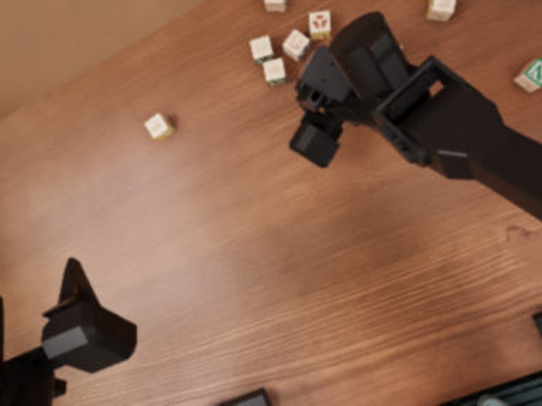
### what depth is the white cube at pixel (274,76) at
59.8 centimetres.

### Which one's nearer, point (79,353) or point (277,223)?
Point (79,353).

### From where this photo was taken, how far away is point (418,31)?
60.3 centimetres.

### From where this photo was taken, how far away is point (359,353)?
62.6 centimetres.

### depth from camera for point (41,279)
68.0 centimetres.

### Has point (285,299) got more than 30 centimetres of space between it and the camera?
Yes.

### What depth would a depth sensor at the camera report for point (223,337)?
64.8 centimetres.

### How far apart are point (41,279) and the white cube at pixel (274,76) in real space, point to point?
53.2 centimetres.

